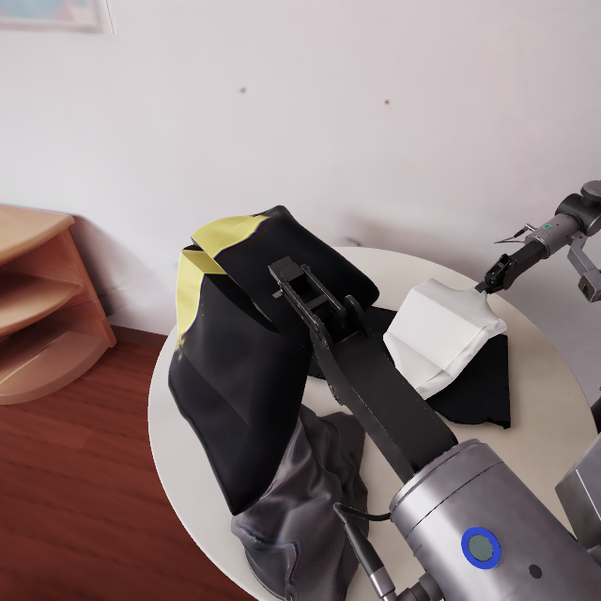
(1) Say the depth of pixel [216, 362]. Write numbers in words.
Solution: three hundred seven millimetres
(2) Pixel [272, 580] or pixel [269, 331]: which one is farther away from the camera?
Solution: pixel [272, 580]
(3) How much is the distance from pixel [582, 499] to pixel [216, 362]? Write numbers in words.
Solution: two hundred thirty-six millimetres
